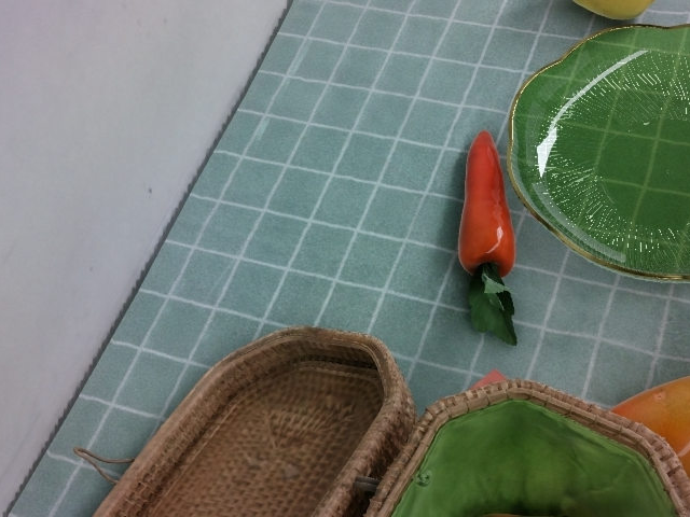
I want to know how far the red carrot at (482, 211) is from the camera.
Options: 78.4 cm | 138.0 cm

78.4 cm

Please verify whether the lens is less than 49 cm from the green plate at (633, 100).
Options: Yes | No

No

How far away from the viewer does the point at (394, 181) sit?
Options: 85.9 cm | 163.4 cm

85.9 cm

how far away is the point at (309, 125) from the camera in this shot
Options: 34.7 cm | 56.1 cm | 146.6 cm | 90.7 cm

90.7 cm

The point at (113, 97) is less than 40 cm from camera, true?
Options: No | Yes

No

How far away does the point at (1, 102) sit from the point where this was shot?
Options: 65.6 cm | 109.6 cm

65.6 cm

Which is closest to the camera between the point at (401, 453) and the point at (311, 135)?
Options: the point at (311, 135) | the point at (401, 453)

the point at (401, 453)

